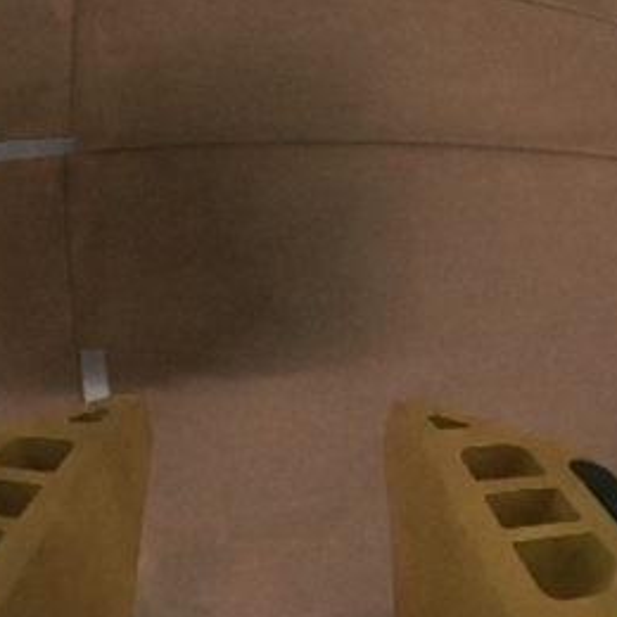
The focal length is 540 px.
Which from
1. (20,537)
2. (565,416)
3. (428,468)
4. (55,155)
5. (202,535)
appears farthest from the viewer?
(565,416)

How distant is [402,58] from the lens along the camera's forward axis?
5.40 inches

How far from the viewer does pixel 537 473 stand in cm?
7.0

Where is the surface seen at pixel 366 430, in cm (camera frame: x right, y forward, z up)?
(1.7, 14.8, -3.4)

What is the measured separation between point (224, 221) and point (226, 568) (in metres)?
0.100

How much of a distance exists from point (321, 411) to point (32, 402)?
0.078 metres

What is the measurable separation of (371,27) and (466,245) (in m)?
0.067

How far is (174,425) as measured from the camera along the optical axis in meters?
0.136

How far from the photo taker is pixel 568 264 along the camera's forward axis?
0.157 metres

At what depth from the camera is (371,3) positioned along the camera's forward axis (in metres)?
0.133

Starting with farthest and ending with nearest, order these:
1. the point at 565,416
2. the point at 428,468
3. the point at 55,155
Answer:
1. the point at 565,416
2. the point at 55,155
3. the point at 428,468

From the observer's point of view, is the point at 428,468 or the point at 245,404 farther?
the point at 245,404

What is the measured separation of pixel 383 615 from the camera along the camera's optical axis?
6.32 inches

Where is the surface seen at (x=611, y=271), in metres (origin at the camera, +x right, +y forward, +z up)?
(0.102, 0.162, 0.012)

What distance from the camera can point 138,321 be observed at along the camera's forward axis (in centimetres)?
13.1

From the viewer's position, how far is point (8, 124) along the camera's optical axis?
11.6 cm

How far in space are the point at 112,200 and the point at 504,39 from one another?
0.124 meters

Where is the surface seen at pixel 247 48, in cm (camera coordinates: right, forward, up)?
(-1.5, 12.8, 6.8)

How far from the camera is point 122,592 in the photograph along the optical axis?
74 mm

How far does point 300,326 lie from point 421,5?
0.323 feet

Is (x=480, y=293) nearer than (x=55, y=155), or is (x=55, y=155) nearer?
(x=55, y=155)

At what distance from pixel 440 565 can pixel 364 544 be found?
0.098 metres
